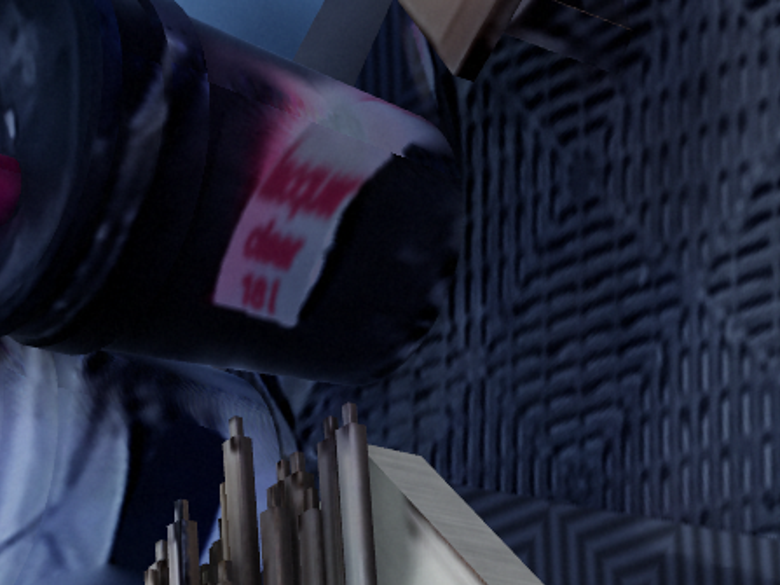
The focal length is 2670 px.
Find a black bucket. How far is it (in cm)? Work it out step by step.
Position in the image: (215, 248)
Opposite edges: (212, 366), (305, 66)
Span in pixels = √((305 - 212)² + (366 - 66)²) = 314 px
True span ≈ 27.4 cm
Distance = focal length × true span / span in pixels = 2670 × 27.4 / 314 = 233.0 cm
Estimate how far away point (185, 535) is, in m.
1.19
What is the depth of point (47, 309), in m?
2.19
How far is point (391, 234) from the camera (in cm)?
234.5
